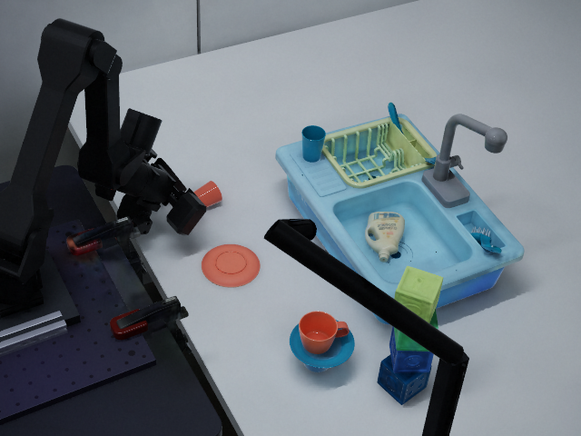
* **less depth (the yellow green dish rack @ 411,147 vs the dark blue block @ 401,383):** the dark blue block
* **depth reading for point 23,197:** 1.36 m
* **the orange plate @ 214,263 to the dark blue block @ 401,383 straight line:** 0.39 m
* **distance camera to the orange cup @ 316,335:** 1.55 m
